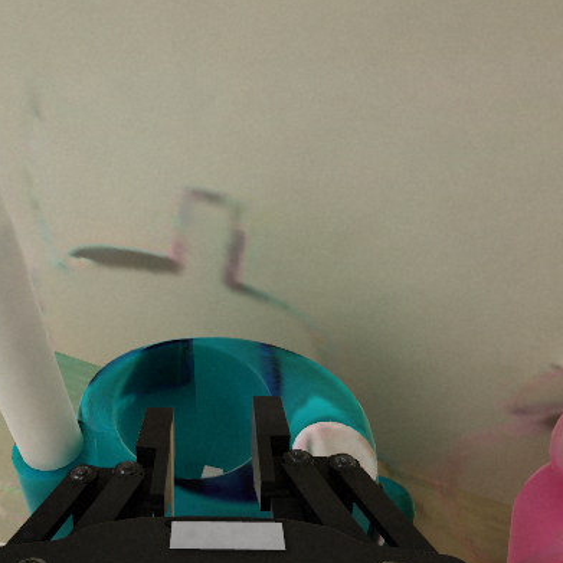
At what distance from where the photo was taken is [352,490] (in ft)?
0.450

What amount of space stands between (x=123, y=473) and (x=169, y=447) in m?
0.015

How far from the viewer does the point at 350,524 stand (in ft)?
0.414

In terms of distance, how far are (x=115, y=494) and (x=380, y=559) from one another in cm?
5.7

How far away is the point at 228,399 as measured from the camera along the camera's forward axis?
0.228 metres

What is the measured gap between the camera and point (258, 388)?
0.209 metres

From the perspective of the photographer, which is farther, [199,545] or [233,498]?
[233,498]

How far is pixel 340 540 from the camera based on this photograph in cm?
11.6

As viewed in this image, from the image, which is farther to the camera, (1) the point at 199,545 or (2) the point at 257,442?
(2) the point at 257,442

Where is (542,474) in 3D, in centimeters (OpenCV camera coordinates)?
(9.2, 6.9, 24.2)

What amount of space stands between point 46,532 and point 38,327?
47 mm

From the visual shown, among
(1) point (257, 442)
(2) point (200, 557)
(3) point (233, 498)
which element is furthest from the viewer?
(3) point (233, 498)

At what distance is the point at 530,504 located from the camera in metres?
0.237

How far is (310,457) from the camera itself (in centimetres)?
14.7

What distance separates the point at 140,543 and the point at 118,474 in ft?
0.107

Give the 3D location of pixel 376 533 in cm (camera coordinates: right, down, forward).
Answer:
(3.1, 8.3, 21.7)

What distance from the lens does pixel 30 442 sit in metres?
0.163

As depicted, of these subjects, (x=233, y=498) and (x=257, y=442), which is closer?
(x=257, y=442)

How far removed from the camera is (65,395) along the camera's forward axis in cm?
16.6

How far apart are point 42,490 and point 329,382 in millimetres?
92

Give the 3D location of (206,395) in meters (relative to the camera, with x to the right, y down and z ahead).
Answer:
(-0.026, 0.039, 0.229)

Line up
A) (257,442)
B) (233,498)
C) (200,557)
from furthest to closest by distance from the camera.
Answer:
1. (233,498)
2. (257,442)
3. (200,557)
